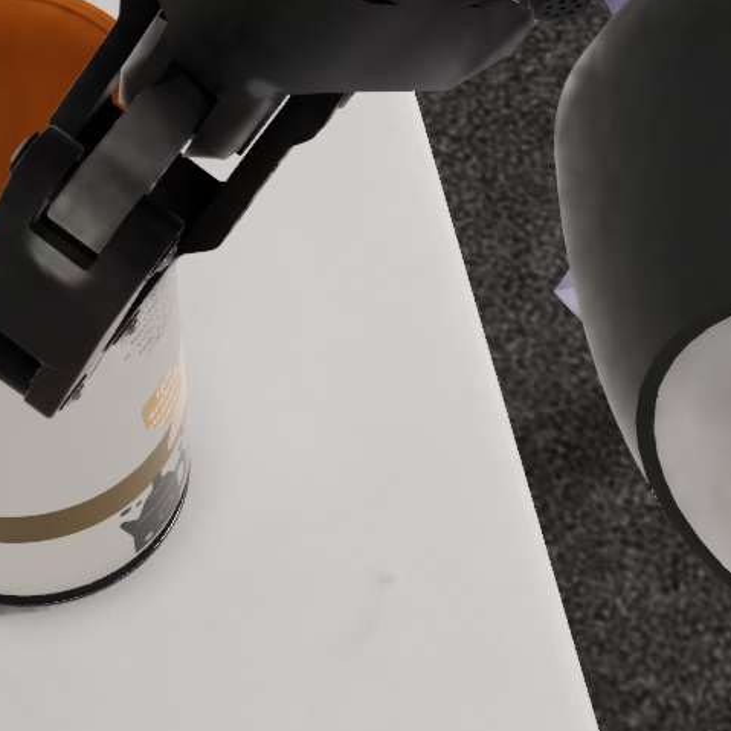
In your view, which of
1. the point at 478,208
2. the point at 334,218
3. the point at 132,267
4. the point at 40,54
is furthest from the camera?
the point at 478,208

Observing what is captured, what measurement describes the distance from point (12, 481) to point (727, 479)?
36.6 cm

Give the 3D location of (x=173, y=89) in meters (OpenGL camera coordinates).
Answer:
(-0.030, 0.042, -0.480)

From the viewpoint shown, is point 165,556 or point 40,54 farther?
point 165,556

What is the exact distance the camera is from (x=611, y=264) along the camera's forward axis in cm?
30.4

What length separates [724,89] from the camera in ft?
0.938

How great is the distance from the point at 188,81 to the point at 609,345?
0.606 ft

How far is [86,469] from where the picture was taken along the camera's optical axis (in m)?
0.655

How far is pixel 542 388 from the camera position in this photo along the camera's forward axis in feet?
5.836

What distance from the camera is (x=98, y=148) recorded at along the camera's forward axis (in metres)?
0.470

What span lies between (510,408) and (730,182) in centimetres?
148.8

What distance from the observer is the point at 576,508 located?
1739mm

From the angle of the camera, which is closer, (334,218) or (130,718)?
(130,718)

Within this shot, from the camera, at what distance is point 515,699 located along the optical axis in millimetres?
691

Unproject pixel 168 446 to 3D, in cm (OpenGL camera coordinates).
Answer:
(-4.3, -1.8, -68.0)

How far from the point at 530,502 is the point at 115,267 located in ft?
0.864

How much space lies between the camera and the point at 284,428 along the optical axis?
72.6 cm

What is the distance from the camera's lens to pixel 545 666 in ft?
2.280

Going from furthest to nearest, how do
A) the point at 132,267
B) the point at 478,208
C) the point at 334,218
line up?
the point at 478,208
the point at 334,218
the point at 132,267

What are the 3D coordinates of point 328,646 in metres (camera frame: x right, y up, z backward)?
(-0.008, -0.063, -0.697)

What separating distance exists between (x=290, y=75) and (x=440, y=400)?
27.1cm

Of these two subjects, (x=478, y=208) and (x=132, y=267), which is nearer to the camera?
(x=132, y=267)

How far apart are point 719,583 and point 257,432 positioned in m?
1.019
